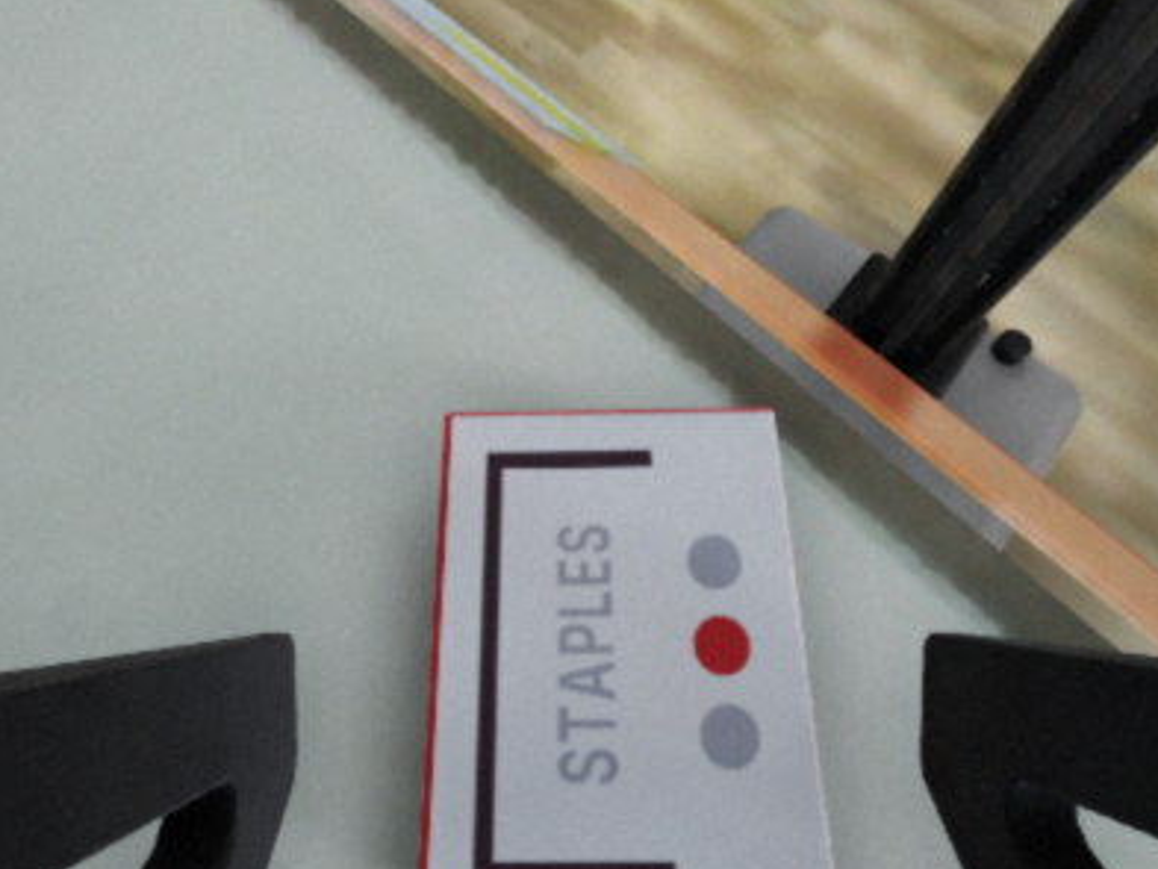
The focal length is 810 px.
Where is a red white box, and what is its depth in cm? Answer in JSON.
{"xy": [643, 767], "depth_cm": 8.1}
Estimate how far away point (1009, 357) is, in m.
0.998
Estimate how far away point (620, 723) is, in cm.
8.2
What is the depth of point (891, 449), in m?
0.970
